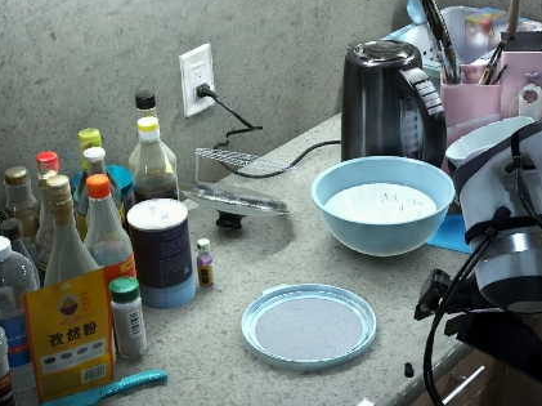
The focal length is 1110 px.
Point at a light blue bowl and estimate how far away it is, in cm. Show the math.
Position in the image: (412, 178)
Endpoints: (316, 206), (449, 206)
Size in pixels = 449 − 316 = 133 px
True size ≈ 19.7 cm
Depth = focal length × true size ÷ size in pixels = 1110 × 19.7 ÷ 133 = 164.4 cm
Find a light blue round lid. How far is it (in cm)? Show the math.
Position in the image: (290, 337)
Endpoints: (242, 327), (375, 327)
Size in pixels = 375 − 242 = 133 px
True size ≈ 18.8 cm
Depth = focal length × true size ÷ size in pixels = 1110 × 18.8 ÷ 133 = 156.9 cm
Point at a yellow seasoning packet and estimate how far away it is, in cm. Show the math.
Position in the image: (77, 351)
Endpoints: (28, 342), (111, 329)
Size in pixels = √((111 − 28)² + (342 − 329)²) = 84 px
True size ≈ 11.2 cm
Depth = focal length × true size ÷ size in pixels = 1110 × 11.2 ÷ 84 = 148.0 cm
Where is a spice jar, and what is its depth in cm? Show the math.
Position in the image: (131, 333)
Endpoints: (116, 331), (144, 326)
Size in pixels = √((144 − 116)² + (331 − 326)²) = 28 px
True size ≈ 3.8 cm
Depth = focal length × true size ÷ size in pixels = 1110 × 3.8 ÷ 28 = 150.6 cm
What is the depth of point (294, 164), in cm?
200.3
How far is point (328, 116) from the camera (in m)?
2.185
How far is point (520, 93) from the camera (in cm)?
184.1
